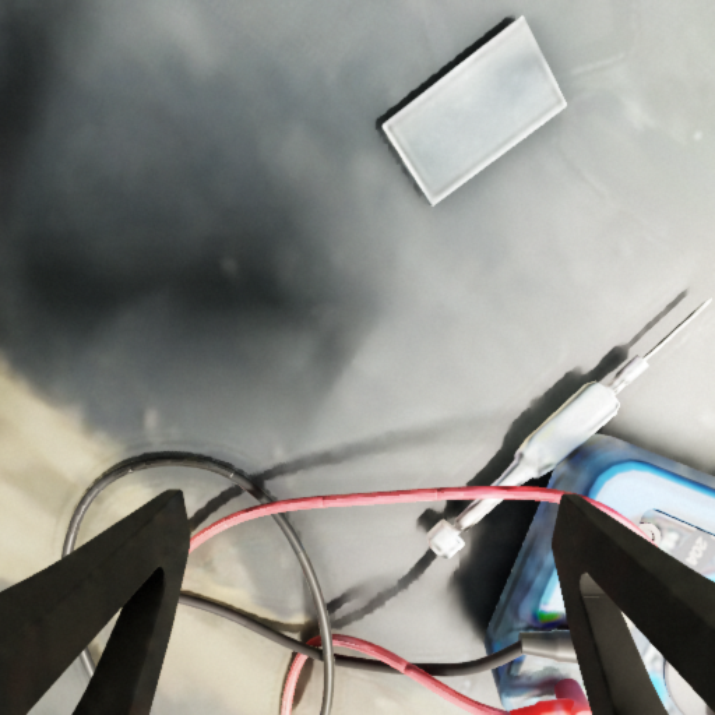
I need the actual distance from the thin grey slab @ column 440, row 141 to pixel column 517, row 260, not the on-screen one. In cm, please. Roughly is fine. around 5 cm
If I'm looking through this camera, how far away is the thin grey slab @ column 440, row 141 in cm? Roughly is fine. around 18 cm
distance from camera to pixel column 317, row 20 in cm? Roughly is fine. around 18 cm
